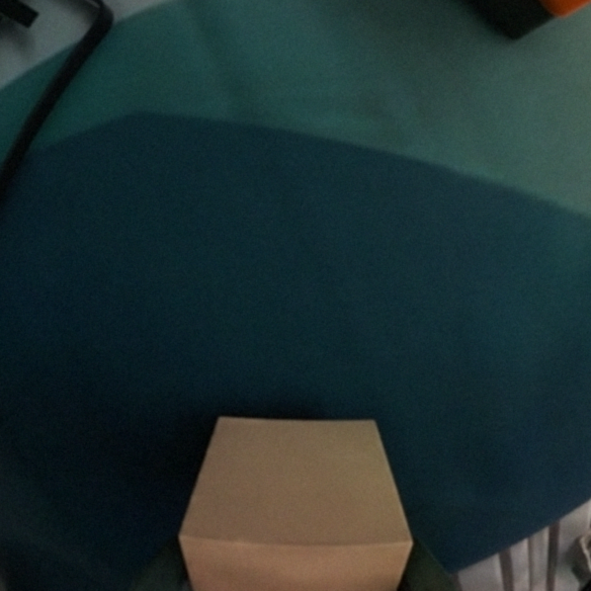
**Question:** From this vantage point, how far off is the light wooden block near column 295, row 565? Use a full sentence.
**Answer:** Seen from the camera, the light wooden block near column 295, row 565 lies at a depth of 8.2 cm.

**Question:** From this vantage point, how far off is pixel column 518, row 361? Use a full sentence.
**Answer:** Seen from the camera, pixel column 518, row 361 lies at a depth of 15.6 cm.

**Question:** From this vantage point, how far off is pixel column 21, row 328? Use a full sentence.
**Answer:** Seen from the camera, pixel column 21, row 328 lies at a depth of 15.1 cm.

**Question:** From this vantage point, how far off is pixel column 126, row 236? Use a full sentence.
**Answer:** Seen from the camera, pixel column 126, row 236 lies at a depth of 14.0 cm.

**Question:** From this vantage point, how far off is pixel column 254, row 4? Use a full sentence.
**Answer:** Seen from the camera, pixel column 254, row 4 lies at a depth of 11.7 cm.

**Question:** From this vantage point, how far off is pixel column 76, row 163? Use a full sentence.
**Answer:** Seen from the camera, pixel column 76, row 163 lies at a depth of 13.2 cm.

